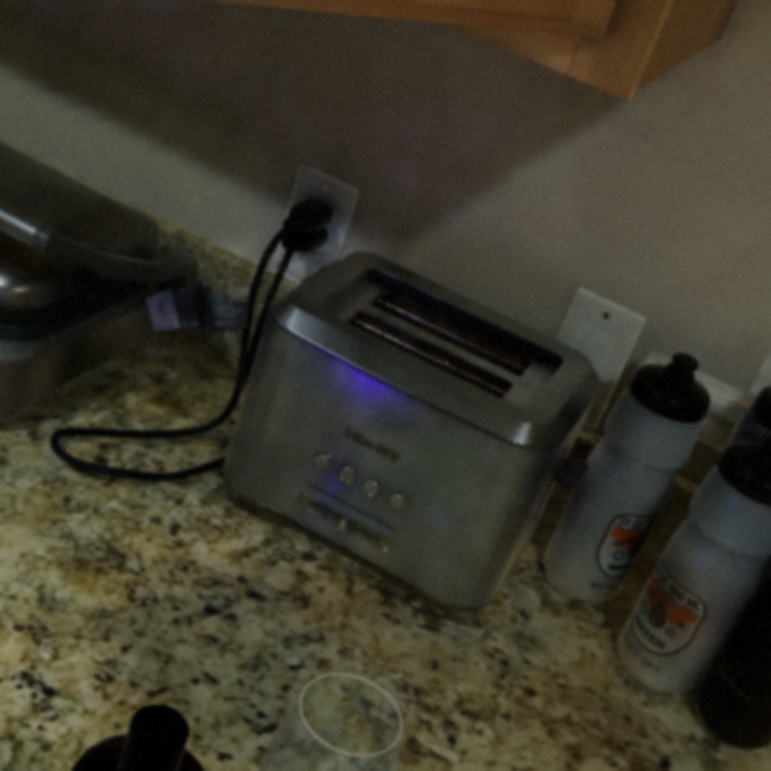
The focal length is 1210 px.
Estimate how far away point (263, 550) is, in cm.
101.3
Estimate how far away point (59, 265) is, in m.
1.044
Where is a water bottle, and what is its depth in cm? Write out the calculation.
Position in the image: (632, 480)
Endpoints: (589, 455), (669, 495)
Size in the image = √((669 − 589)² + (495 − 455)²) = 89 px
Physical size ≈ 7.4 cm
Depth = focal length × physical size ÷ size in the image = 1210 × 7.4 ÷ 89 = 100.6 cm
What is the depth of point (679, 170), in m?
1.016
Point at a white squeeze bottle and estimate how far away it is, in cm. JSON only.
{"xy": [727, 559], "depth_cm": 92.7}
